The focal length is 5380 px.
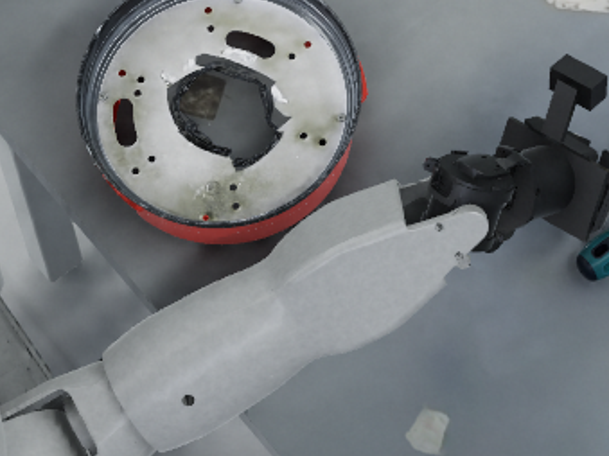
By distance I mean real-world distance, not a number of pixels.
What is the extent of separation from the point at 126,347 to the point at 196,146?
24.3 centimetres

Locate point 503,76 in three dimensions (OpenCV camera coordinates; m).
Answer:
(0.169, -0.129, 4.559)

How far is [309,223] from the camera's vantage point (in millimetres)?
4340

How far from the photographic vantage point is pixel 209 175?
14.747 feet

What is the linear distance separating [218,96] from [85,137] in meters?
0.145

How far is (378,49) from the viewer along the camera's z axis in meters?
4.578

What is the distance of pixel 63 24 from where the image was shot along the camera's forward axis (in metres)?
4.609

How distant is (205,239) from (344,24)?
0.764ft

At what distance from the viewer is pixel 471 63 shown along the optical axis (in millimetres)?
4566

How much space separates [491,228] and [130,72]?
398 mm

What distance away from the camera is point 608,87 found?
454.8cm

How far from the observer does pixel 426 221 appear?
4.277m

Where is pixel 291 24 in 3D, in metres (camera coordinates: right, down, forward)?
(-0.011, -0.172, 4.544)

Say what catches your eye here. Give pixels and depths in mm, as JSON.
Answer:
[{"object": "long green handled screwdriver", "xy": [597, 259], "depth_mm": 4450}, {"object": "round base plate", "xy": [189, 169], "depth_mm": 4498}]

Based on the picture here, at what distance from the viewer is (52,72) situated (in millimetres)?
4591
